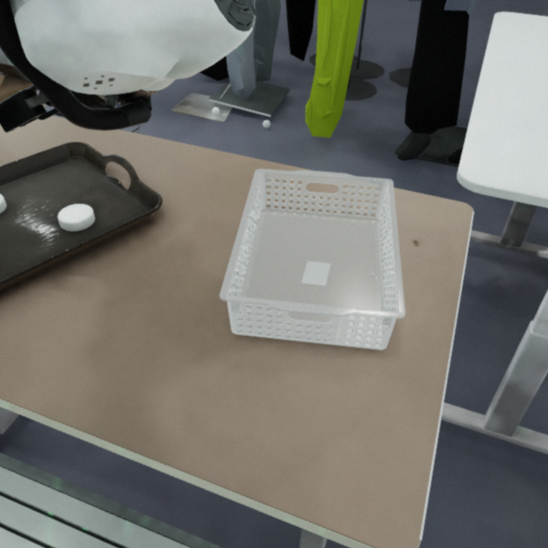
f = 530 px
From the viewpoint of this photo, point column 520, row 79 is 1.30 m away.
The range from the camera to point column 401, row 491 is 0.52 m.
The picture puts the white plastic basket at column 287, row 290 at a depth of 0.72 m.
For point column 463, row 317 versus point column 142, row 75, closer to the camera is point column 142, row 75.
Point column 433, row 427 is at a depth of 0.57 m.
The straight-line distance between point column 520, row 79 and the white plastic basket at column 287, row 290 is 0.97 m.
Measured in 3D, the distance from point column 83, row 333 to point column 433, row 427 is 0.43 m.
